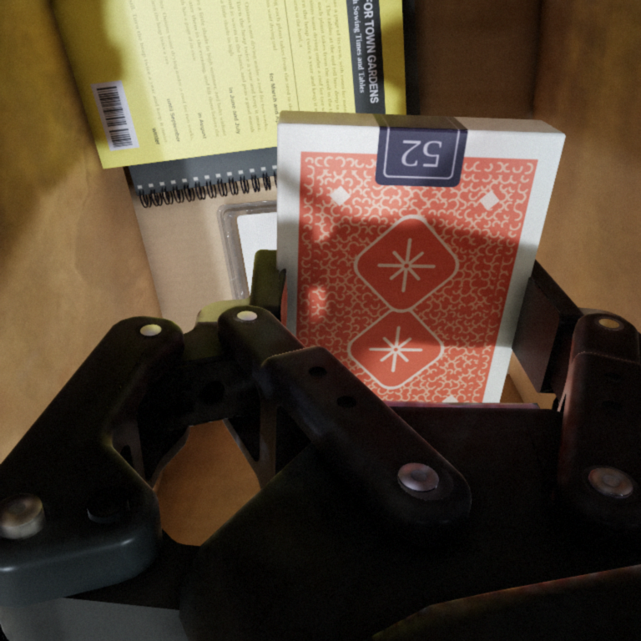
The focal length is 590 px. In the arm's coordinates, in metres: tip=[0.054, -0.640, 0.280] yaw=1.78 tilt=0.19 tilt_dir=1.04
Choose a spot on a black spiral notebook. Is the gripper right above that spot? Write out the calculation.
Black spiral notebook: at (209, 174)
Where the gripper would land: (283, 66)
Gap right in the picture ≈ -0.050 m
Gap up in the picture ≈ -0.082 m
Picture right, in the arm's axes = (cos(yaw), sin(yaw)) = (cos(1.78), sin(1.78)) = (-0.208, 0.978)
Picture up, in the arm's axes = (-sin(yaw), cos(yaw)) = (-0.978, -0.208)
Move = gap right × picture right + gap up × picture up = -0.050 × (-0.208, 0.978) + (-0.082) × (-0.978, -0.208) = (0.091, -0.032) m
Goal = tip + move = (0.054, -0.640) + (0.091, -0.032) = (0.145, -0.672) m
Distance to move = √(0.091² + (-0.032)²) = 0.096 m
Lined up (within 0.02 m)? 0.096 ≥ 0.02, so no
